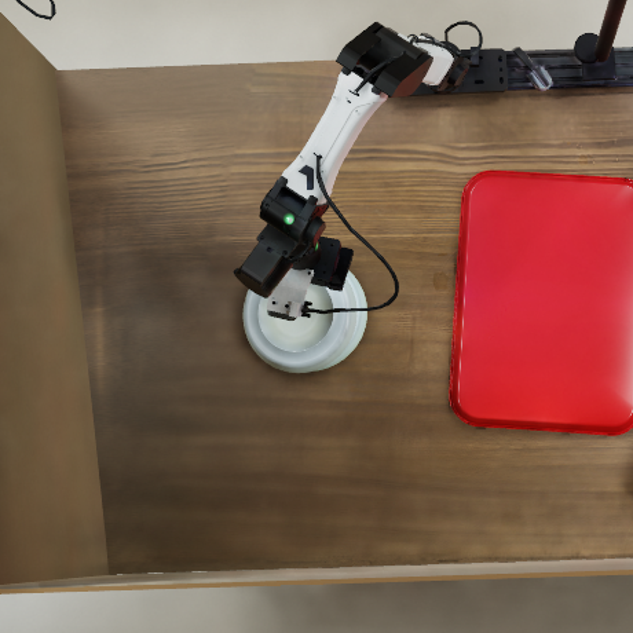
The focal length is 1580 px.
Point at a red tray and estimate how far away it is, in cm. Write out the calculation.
Pixel: (540, 339)
Edges: (543, 430), (559, 173)
Apparent span = √((559 − 543)² + (430 − 173)²) = 257 px
True span ≈ 40.5 cm
Depth = focal length × true span / apparent span = 1580 × 40.5 / 257 = 249.0 cm
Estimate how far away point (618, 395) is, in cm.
242.8
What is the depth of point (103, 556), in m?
2.407
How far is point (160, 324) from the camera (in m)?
2.482
